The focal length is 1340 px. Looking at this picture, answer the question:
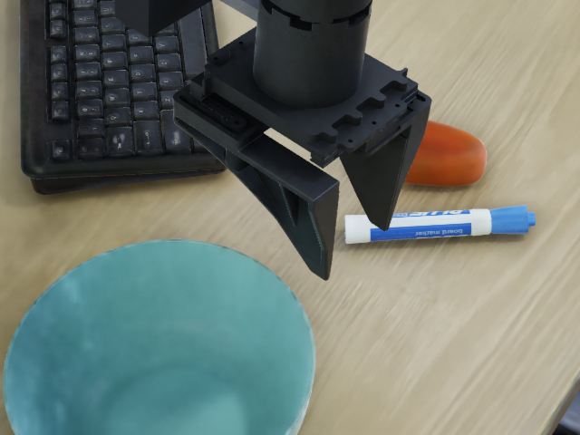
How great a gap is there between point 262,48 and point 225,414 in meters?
0.224

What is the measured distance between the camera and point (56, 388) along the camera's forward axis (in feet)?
2.541

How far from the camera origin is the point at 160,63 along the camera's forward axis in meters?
0.950

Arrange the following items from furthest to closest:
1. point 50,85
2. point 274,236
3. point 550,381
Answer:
point 50,85
point 274,236
point 550,381

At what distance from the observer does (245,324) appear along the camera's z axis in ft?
2.611

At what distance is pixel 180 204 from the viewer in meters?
0.891

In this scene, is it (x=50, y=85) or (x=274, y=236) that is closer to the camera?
(x=274, y=236)

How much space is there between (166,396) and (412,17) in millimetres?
369

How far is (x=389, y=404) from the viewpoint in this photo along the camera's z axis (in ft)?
2.563

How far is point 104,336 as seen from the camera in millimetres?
799

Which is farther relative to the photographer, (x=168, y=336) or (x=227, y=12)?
(x=227, y=12)

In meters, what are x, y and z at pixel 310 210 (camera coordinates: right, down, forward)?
(0.010, -0.003, 0.681)

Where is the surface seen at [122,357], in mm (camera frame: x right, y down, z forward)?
(-100, 84, 802)

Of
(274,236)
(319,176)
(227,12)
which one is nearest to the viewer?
(319,176)

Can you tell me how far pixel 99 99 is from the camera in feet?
3.043

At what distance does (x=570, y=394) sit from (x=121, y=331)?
0.881 feet

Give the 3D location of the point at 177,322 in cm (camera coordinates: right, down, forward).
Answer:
(-6.8, 6.3, 80.9)

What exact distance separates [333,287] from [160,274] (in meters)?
0.113

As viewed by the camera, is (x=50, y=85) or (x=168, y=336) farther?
(x=50, y=85)

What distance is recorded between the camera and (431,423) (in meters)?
0.771

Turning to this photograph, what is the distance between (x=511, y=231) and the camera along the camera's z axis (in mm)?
850

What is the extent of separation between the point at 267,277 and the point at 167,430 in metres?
0.105

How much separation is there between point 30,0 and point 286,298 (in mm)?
367
